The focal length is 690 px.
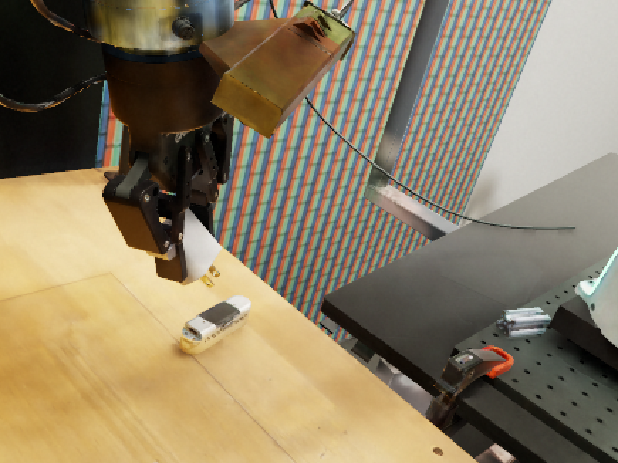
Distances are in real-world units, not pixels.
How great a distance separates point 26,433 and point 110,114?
2.066 ft

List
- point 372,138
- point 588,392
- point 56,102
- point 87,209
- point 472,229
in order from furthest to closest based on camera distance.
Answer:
1. point 372,138
2. point 472,229
3. point 87,209
4. point 588,392
5. point 56,102

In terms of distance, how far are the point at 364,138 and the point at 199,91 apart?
1130 millimetres

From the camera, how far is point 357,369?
25.89 inches

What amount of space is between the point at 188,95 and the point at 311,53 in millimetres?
77

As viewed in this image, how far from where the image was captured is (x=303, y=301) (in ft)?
5.55

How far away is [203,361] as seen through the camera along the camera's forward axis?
613mm

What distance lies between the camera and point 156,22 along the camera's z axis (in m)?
0.37

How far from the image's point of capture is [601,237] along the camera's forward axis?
1.07m

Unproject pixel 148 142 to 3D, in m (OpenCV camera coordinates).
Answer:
(-0.098, -0.054, 0.423)

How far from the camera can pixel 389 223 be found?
1795 millimetres

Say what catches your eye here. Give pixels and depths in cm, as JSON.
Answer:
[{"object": "white charging adaptor", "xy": [198, 257], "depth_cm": 50.4}]

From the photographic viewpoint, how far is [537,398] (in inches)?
25.35

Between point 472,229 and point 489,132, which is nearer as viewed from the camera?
point 472,229

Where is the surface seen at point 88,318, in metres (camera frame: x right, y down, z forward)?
(-0.201, 0.080, 0.624)

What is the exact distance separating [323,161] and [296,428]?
3.090ft

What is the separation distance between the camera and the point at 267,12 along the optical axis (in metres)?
1.14
